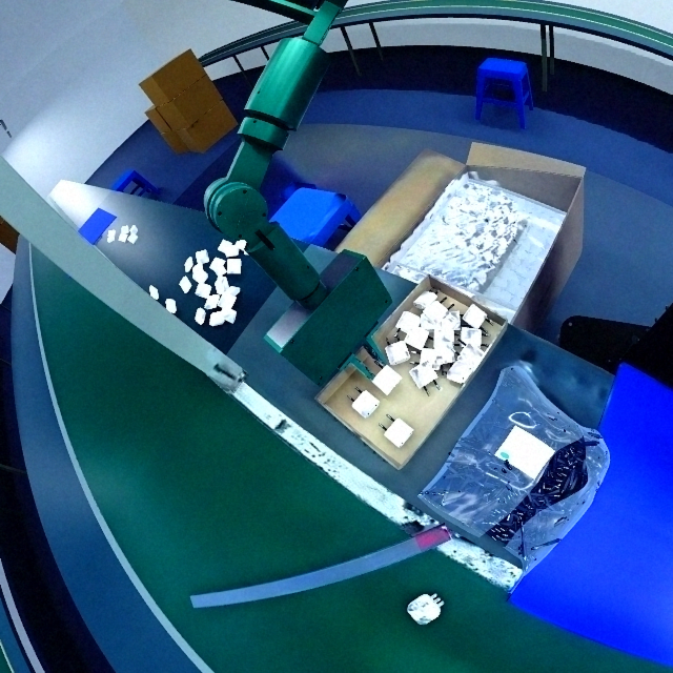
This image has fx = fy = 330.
how far away is point x=67, y=331 from the brown carton seen at x=541, y=172
(A) 178.3 cm
(B) 86.0 cm
Answer:
A
How long would a straight line from point x=425, y=285 to the long thin bar seen at x=380, y=555 be?
(A) 45.3 cm
(B) 82.2 cm
Answer:
A
Which sits closer to the camera, the brown carton seen at x=541, y=172 or the long thin bar seen at x=380, y=555, in this frame?
(A) the brown carton
(B) the long thin bar
Answer:
B
In three-dimensional space, how far apart are point x=579, y=280 and point x=137, y=427?
(A) 313.3 cm
(B) 173.6 cm
Answer:
B
Which is nearer to the camera, would you say: point x=67, y=331 or point x=51, y=534?
(A) point x=51, y=534
(B) point x=67, y=331
Answer:
A
camera to point x=412, y=357 distance pls
(A) 54.6 cm
(B) 103.8 cm
Answer:
A
